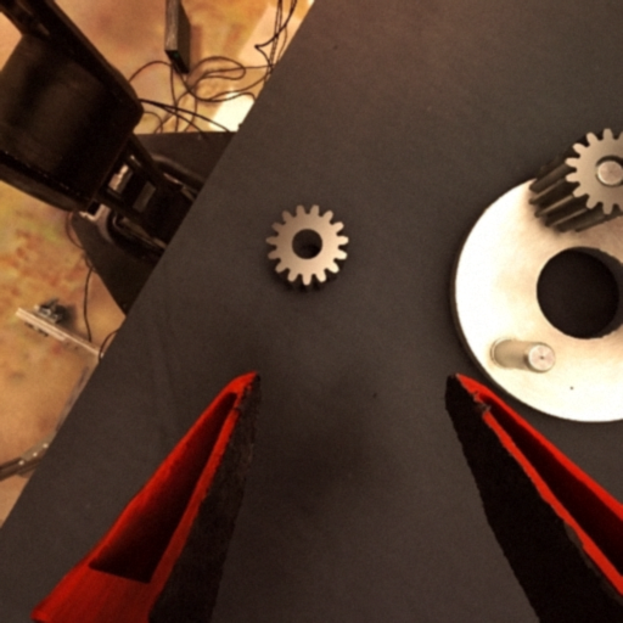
depth from camera for the point at (441,402)
Give it in centimeters.
16.4 cm.
The silver gear at (561,189) is how far from the camera (centimeters)?
14.3 cm.
Camera-to-point at (241,46) range (centimeters)?
114.9 cm.
Give the depth of the silver carrier at (509,224) relative to the camera. Give it in centimeters.
16.1 cm.
The point at (495,342) — depth (centimeters)?
15.6 cm.
